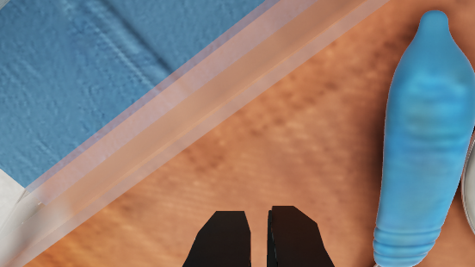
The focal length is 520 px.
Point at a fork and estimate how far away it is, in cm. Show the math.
Location: (418, 208)
Endpoints: (382, 174), (456, 189)
Apparent size = √((456 - 382)² + (189 - 174)²) = 76 px
True size ≈ 2.2 cm
Distance = focal length × true size / apparent size = 520 × 2.2 / 76 = 15.1 cm
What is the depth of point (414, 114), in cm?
13.4
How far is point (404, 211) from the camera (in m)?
0.150
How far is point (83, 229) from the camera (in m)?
0.176
